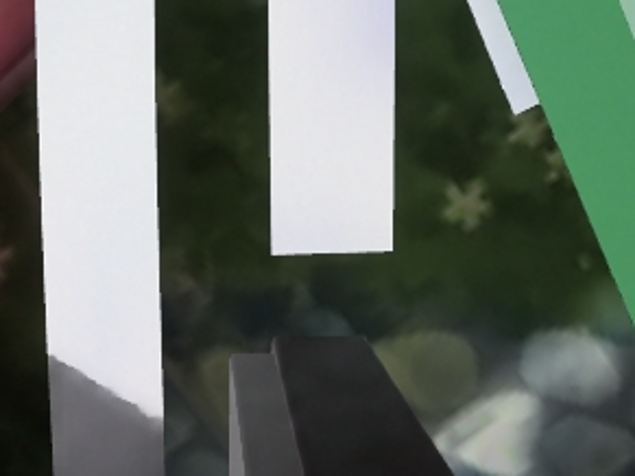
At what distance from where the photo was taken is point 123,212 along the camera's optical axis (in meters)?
0.10

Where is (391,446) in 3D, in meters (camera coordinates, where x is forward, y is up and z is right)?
(0.075, -0.011, 0.004)

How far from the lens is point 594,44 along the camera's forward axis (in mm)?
105

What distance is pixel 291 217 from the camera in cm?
10.3

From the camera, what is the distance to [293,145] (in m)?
0.10

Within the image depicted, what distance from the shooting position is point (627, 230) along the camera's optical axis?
0.11 m

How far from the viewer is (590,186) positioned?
10.7 cm

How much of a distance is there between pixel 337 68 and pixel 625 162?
0.02 metres

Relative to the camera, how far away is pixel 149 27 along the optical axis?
99 mm

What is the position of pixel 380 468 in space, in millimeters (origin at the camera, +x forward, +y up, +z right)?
(72, -12, 3)

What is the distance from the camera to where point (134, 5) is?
0.325 ft

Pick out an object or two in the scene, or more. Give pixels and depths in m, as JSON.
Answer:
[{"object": "straight white strip", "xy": [121, 287], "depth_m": 0.103}]
